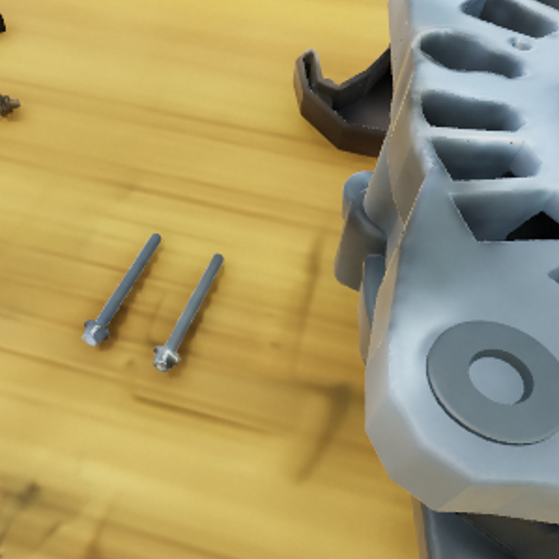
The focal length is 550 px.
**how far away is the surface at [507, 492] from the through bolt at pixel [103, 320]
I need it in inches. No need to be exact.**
6 inches

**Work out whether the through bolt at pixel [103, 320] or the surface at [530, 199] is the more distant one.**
the through bolt at pixel [103, 320]

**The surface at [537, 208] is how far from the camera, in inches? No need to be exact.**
4 inches

